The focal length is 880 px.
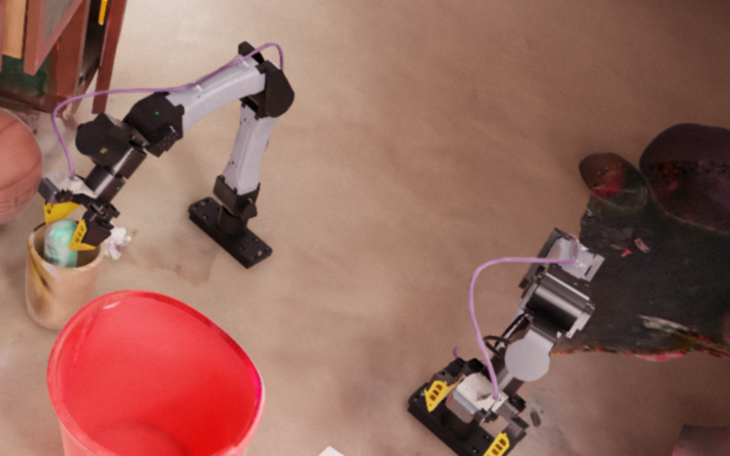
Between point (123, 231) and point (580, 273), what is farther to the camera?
point (123, 231)

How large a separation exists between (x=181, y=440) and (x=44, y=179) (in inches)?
19.02

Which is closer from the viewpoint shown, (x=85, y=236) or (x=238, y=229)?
(x=85, y=236)

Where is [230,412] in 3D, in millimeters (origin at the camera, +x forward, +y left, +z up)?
(1325, 205, -282)

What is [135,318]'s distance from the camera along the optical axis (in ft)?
4.304

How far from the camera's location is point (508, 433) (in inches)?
48.11

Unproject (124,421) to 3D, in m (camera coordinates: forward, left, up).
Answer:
(1.442, 0.402, -0.325)

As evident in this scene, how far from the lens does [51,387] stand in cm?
112.1

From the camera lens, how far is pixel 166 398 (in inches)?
55.93

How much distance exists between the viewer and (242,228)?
1.826 metres

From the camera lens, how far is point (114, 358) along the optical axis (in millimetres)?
1341

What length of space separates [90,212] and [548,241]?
29.18 inches

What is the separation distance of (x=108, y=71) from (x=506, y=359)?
1.018 m

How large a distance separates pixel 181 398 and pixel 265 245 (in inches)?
19.95

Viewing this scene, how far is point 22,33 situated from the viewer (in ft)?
3.585

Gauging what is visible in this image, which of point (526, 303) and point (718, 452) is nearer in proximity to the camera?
point (526, 303)

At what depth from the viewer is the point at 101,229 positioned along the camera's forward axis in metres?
1.426
